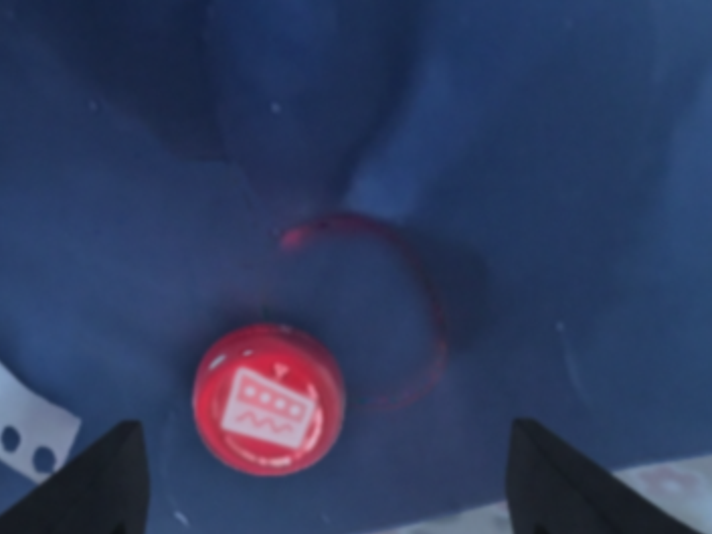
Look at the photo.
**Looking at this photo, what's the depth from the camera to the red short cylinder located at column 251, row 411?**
I'd say 17.4 cm.

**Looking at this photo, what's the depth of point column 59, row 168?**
I'd say 16.0 cm.

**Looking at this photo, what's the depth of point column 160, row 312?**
I'd say 17.8 cm.

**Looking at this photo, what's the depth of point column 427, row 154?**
I'd say 16.7 cm.

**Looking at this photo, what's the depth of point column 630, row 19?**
I'd say 15.8 cm.

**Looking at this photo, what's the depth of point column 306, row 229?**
I'd say 17.2 cm.

